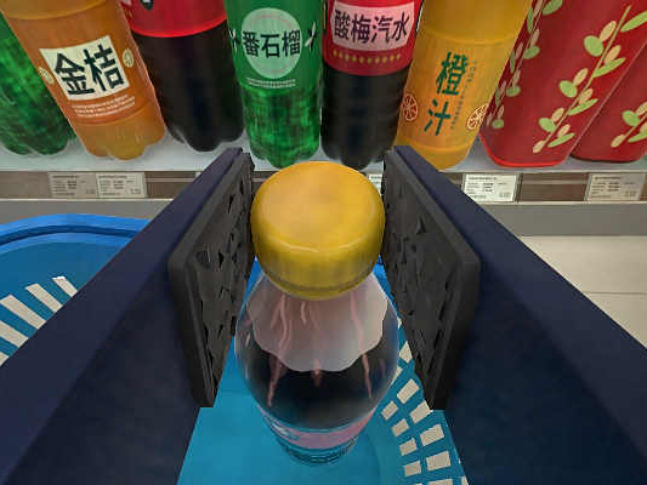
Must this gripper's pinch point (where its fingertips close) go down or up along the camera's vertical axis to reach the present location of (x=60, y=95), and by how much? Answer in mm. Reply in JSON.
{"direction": "up", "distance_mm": 145}

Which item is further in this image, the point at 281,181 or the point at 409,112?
the point at 409,112

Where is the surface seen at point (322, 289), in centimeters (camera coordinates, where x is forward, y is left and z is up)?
(7.6, 0.0, -1.0)

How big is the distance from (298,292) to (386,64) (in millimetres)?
315

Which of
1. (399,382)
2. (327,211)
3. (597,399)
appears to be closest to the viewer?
(597,399)

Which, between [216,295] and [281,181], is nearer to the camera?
[216,295]

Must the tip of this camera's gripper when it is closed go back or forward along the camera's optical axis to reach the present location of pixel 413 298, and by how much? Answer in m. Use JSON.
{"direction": "back", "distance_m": 0.030}

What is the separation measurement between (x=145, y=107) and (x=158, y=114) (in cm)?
2.9

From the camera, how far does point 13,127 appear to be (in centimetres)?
40.4

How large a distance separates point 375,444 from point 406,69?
1.262 feet

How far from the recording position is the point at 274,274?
7.7cm

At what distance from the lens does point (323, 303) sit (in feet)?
0.282

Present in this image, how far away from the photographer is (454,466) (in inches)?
10.20

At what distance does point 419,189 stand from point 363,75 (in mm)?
315

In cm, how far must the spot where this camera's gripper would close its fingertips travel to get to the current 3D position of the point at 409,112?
34.8

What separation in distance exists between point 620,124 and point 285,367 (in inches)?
18.77

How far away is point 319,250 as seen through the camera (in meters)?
0.069

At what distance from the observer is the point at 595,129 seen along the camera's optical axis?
0.423m

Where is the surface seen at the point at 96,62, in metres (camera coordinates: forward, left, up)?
(0.350, 0.226, 0.179)

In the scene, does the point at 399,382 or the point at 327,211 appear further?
the point at 399,382

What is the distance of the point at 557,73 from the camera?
1.160ft

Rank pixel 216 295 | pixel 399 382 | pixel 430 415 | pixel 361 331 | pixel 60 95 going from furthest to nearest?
pixel 60 95, pixel 399 382, pixel 430 415, pixel 361 331, pixel 216 295

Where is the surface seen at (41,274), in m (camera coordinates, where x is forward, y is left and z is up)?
(0.270, 0.219, -0.025)

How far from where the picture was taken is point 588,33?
0.325 m

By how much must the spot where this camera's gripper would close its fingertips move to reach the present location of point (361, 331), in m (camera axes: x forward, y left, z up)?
(0.007, -0.012, -0.034)

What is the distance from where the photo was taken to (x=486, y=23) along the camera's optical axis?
0.310 meters

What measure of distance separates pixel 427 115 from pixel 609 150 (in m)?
0.224
